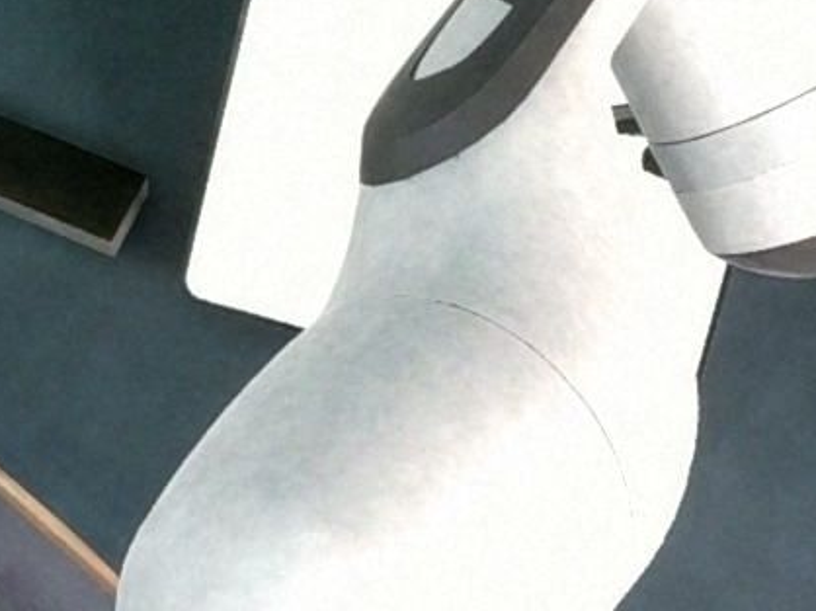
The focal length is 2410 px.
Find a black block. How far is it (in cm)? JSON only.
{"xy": [84, 196], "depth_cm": 142.1}
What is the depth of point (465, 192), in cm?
66.4
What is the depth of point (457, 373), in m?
0.601
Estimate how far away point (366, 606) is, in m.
0.549
